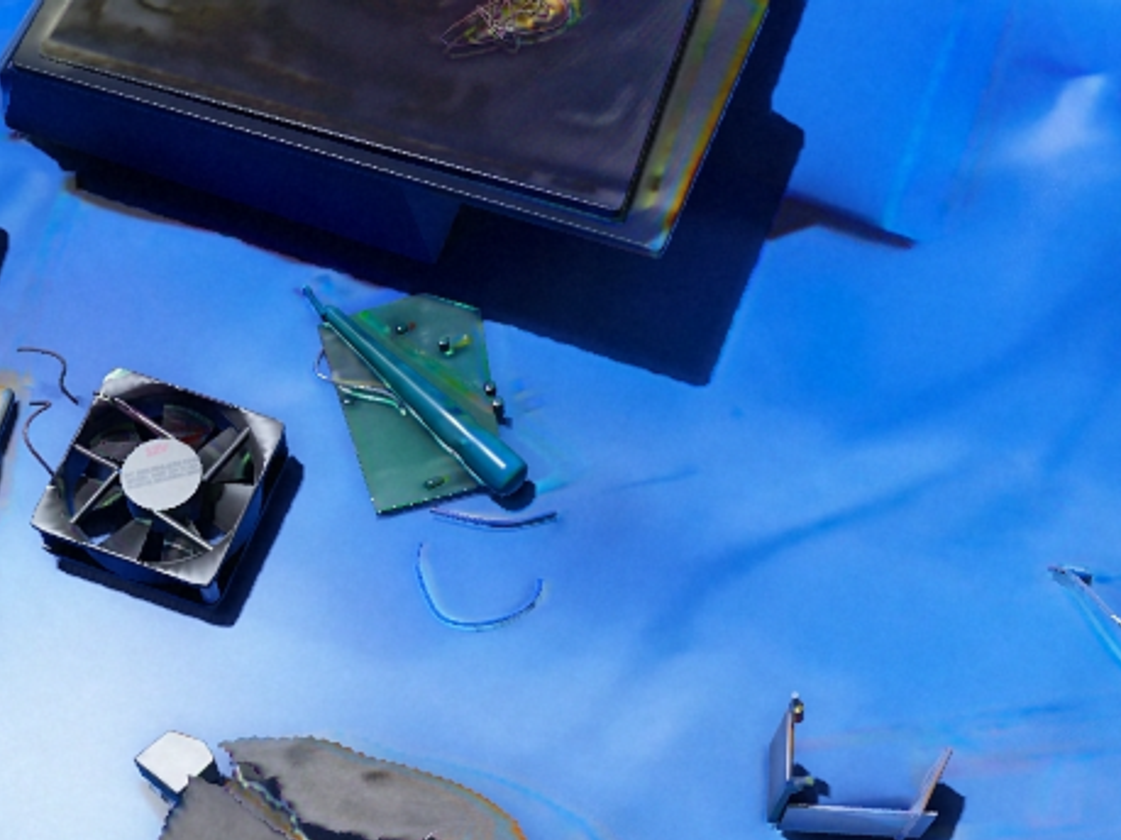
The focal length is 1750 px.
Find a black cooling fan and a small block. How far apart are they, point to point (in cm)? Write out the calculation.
Black cooling fan: pixel (189, 560), depth ≈ 69.0 cm
Small block: pixel (167, 765), depth ≈ 65.9 cm
Offset in the image plane ≈ 7.6 cm
Depth offset = 69.0 - 65.9 = 3.1 cm
Straight-line distance = √(offset in the image plane² + depth offset²) = √(7.6² + 3.1²) = 8.2 cm
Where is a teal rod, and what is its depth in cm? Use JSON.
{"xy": [426, 399], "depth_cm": 73.3}
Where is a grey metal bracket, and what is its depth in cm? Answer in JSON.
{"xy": [899, 819], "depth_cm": 64.3}
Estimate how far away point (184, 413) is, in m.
0.73
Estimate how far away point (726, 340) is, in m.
0.76
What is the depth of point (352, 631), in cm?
70.3
